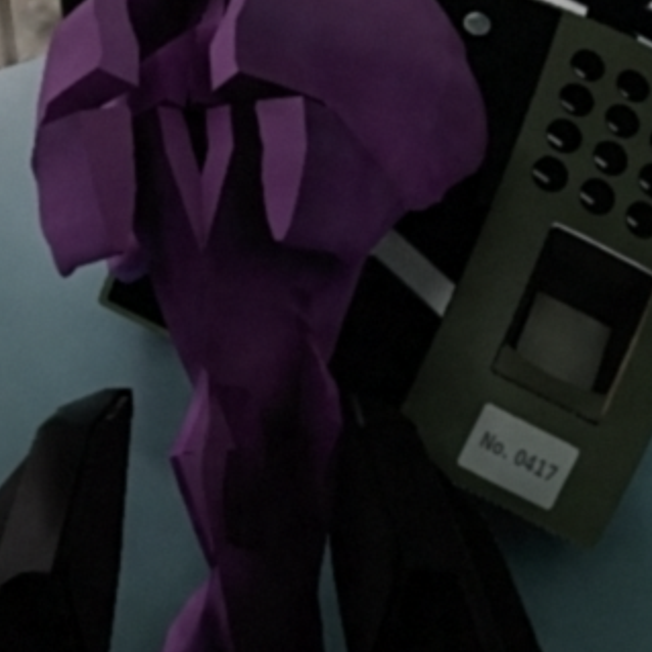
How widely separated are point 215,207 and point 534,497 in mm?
110

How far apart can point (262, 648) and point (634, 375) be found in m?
0.116

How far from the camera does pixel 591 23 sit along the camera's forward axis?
14.5 cm

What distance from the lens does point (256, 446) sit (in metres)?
0.073

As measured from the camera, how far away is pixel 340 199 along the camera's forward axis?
72 millimetres

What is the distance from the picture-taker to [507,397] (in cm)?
14.5

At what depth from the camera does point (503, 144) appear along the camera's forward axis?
0.148m

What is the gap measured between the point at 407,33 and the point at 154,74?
0.133 ft

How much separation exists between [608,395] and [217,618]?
0.381ft

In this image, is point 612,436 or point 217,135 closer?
point 217,135

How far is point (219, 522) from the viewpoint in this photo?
0.219 ft

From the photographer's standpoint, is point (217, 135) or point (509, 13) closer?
point (217, 135)

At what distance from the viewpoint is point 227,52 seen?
0.072 metres

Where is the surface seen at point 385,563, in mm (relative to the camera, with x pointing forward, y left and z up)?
(61, -7, -25)

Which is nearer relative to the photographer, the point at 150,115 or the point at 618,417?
the point at 150,115

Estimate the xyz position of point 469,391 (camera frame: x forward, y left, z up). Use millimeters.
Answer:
(147, -35, -15)

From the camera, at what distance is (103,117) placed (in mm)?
69
